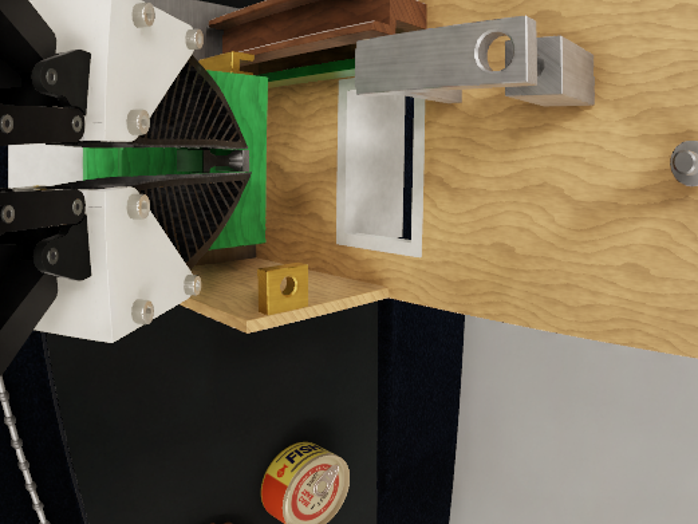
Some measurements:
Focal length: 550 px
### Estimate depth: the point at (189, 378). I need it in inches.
14.5 in

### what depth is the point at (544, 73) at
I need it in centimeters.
18.2 cm

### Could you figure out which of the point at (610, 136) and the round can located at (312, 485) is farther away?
the round can located at (312, 485)

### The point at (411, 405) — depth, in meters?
0.575 m

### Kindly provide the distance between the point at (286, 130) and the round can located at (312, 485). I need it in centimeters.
28.6 cm

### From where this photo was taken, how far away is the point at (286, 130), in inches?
13.4 in

